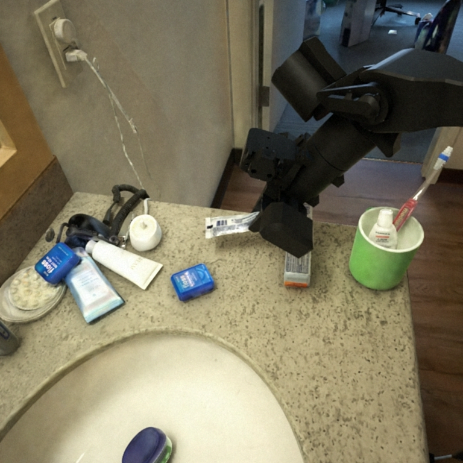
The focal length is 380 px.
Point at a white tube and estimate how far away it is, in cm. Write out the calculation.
Location: (121, 262)
Edges: (96, 243), (153, 277)
Size in the image = sqrt((153 - 96)**2 + (277 - 243)**2) = 66 px
Real size ~ 9.7 cm
Distance from the camera = focal length * real size / size in the image = 380 * 9.7 / 66 = 55.8 cm
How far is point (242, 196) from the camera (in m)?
1.920
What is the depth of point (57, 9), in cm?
58.2
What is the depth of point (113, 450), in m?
0.507
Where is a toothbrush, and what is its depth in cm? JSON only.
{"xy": [411, 207], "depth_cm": 46.3}
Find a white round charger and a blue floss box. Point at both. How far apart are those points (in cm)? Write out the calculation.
White round charger: pixel (143, 239), depth ~ 54.8 cm
Blue floss box: pixel (198, 277), depth ~ 50.8 cm
Offset across the image ~ 9.7 cm
Depth offset = 54.8 - 50.8 = 4.0 cm
Total distance = sqrt(offset across the image**2 + depth offset**2) = sqrt(9.7**2 + 4.0**2) = 10.5 cm
